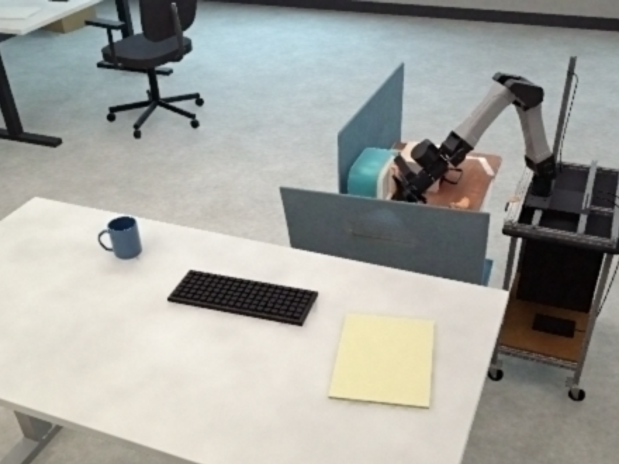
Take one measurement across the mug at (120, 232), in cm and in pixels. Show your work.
Real size ≈ 11.8 cm
Edges: (120, 216), (120, 258)
Size in pixels = 258 - 216 = 42 px
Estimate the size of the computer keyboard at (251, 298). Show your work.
Real size ≈ 35.4 cm
Edges: (177, 286), (310, 309)
Size in pixels = sqrt((310 - 177)^2 + (309 - 286)^2) = 135 px
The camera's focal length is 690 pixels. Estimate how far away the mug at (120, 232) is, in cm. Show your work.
Depth = focal length * real size / size in pixels = 690 * 11.8 / 42 = 193.9 cm
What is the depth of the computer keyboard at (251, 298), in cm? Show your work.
Depth = focal length * real size / size in pixels = 690 * 35.4 / 135 = 180.9 cm
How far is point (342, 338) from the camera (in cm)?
159.4
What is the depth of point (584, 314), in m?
2.50
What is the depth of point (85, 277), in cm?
184.1
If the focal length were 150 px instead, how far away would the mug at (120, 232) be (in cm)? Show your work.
Depth = focal length * real size / size in pixels = 150 * 11.8 / 42 = 42.1 cm
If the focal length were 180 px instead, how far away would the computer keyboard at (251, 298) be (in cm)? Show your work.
Depth = focal length * real size / size in pixels = 180 * 35.4 / 135 = 47.2 cm
